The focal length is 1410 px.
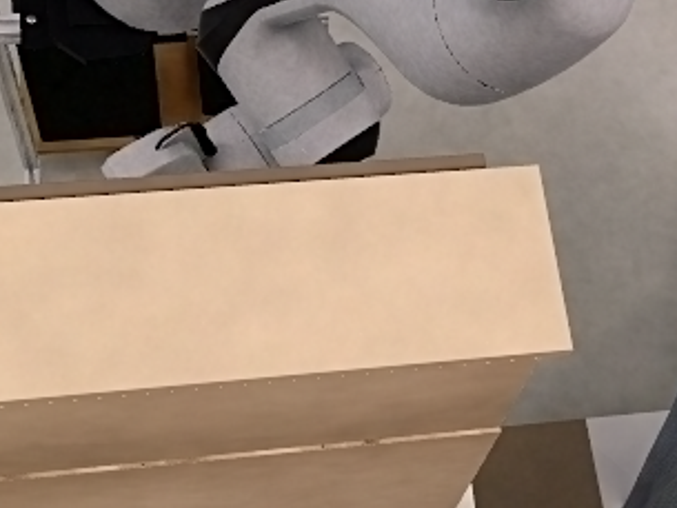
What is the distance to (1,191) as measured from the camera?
74.8 centimetres

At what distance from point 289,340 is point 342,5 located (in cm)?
38.5

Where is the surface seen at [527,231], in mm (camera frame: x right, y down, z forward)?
(102, -12, 758)

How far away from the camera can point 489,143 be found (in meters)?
2.053

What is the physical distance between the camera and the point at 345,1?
103.0cm

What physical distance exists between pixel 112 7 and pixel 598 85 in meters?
1.028

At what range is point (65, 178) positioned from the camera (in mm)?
1985

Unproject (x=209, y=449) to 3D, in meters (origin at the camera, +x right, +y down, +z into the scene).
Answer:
(-0.074, 0.113, 0.821)

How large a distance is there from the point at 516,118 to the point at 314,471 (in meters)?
1.267

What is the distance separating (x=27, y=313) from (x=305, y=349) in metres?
0.141

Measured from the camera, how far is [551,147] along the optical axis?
205.7 centimetres

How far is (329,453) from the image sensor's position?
84.9 centimetres

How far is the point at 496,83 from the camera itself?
95.6 centimetres

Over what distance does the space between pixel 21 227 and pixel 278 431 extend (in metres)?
0.185

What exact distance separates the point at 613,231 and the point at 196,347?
4.501 ft

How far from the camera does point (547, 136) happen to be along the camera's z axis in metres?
2.064

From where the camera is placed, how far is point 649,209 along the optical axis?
6.648ft

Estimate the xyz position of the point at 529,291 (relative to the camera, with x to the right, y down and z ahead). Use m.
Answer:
(0.101, 0.020, 0.744)
